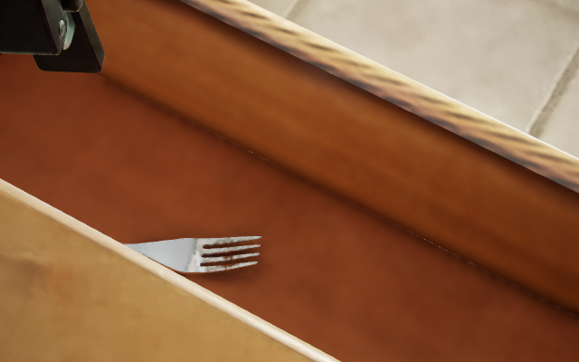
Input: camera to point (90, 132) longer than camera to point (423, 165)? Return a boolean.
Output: True
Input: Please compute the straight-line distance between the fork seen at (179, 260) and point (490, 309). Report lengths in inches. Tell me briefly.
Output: Straight-line distance, the fork seen at (179, 260) to point (490, 309): 7.0 inches.
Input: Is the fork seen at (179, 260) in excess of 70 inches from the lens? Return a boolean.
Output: False
